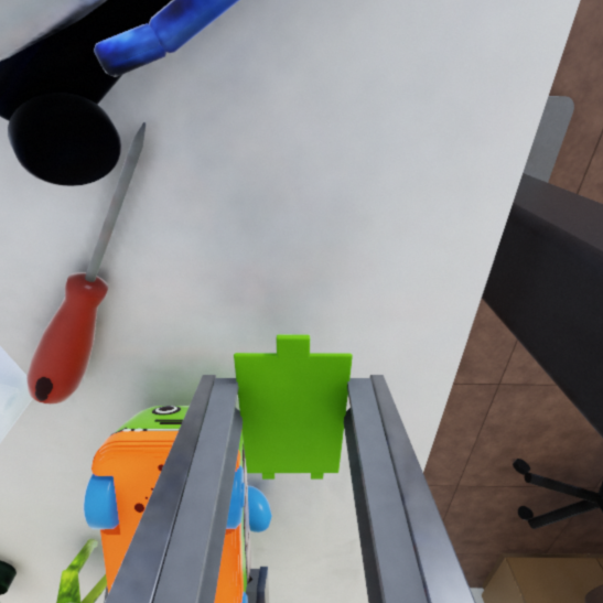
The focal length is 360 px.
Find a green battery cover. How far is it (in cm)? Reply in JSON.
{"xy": [292, 426], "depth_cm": 12.5}
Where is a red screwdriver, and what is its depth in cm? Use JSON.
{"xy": [76, 332], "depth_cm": 16.2}
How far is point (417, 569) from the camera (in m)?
0.069
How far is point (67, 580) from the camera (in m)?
0.261
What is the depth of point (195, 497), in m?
0.082
